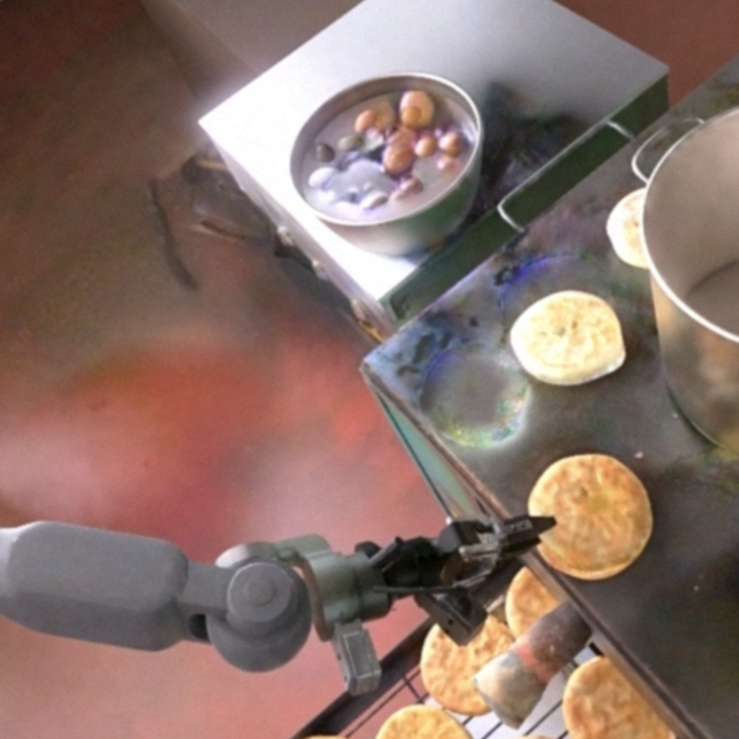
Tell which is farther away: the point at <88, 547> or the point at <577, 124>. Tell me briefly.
The point at <577, 124>, I'd say.
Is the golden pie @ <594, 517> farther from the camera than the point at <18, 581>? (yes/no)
Yes.
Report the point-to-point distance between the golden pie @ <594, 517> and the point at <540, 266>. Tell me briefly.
About 356 mm apart.
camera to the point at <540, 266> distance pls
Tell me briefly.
Estimated at 1189 mm.
